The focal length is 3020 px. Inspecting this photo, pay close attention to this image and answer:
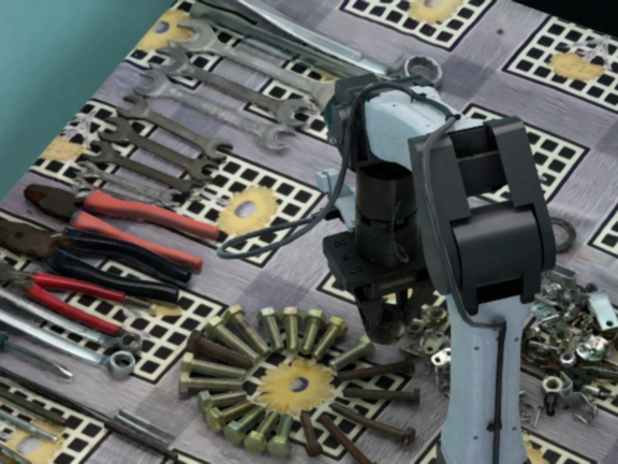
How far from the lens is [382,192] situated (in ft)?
8.611

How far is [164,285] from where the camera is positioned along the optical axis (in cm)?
286.2

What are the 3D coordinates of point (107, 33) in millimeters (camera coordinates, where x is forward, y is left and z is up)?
(3256, 217, 213)

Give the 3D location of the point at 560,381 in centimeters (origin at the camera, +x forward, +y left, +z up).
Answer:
(279.3, -23.2, -13.8)

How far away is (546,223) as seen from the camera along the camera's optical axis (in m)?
2.366

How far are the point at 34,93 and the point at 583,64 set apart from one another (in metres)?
0.569

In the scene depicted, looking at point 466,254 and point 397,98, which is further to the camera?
point 397,98

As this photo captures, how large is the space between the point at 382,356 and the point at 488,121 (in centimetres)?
48.6

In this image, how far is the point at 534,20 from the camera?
314.2 cm

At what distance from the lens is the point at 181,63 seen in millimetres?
3087

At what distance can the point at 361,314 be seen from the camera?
9.070 ft

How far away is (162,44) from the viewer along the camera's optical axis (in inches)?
122.69

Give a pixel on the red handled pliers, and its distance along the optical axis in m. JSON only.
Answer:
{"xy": [8, 271], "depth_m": 2.880}

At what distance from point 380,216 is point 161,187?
15.48 inches

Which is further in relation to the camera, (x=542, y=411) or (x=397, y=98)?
(x=542, y=411)

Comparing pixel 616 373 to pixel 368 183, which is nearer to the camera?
pixel 368 183

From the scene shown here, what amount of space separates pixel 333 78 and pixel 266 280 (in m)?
0.285

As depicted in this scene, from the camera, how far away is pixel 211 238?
2.922m
